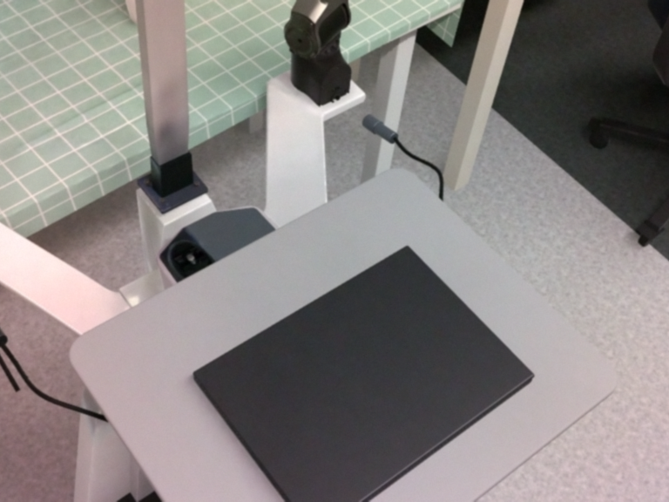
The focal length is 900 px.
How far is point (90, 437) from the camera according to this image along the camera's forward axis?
139.1 cm

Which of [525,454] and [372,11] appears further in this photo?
[372,11]

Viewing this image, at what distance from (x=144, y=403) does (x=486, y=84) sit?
1.29m

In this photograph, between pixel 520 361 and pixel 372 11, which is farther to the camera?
pixel 372 11

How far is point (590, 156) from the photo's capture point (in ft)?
7.99

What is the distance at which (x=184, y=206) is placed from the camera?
125.4cm

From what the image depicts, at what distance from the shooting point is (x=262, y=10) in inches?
61.17

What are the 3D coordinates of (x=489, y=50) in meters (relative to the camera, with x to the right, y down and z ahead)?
(0.336, -0.436, 1.960)

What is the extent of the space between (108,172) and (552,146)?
4.809ft

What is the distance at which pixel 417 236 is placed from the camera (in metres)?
1.18

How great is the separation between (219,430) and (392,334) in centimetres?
22.9

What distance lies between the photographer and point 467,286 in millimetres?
1135

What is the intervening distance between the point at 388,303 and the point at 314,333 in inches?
3.93

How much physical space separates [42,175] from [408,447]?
67.0 cm

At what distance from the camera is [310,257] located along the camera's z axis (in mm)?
1141

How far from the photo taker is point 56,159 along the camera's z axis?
4.305ft

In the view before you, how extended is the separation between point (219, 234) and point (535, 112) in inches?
59.96

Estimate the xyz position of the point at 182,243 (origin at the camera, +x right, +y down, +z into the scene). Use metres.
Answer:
(-0.204, -0.010, 1.212)

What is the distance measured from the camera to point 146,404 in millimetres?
1000

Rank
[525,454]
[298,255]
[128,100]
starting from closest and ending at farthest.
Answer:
[525,454] → [298,255] → [128,100]

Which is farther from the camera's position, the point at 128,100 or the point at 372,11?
the point at 372,11

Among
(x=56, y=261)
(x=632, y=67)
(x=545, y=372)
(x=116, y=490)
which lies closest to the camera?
(x=545, y=372)

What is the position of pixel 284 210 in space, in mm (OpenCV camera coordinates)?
(-75, -60, 1348)
